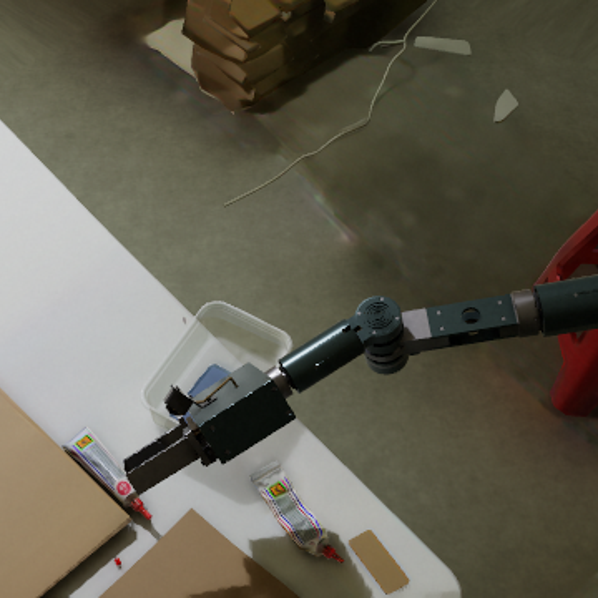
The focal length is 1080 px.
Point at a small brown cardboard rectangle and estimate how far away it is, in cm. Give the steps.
Position in the image: (394, 573)
Opposite edges: (359, 534), (398, 588)
Span in the image = √((398 - 359)² + (588 - 534)²) = 67 px
Physical span ≈ 7.0 cm
Distance from the camera = focal length × physical span / span in the image = 1080 × 7.0 / 67 = 112.8 cm
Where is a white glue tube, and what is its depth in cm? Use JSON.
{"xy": [103, 470], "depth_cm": 121.5}
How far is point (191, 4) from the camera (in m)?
2.72
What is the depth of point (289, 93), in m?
2.77
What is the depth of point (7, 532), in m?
1.17
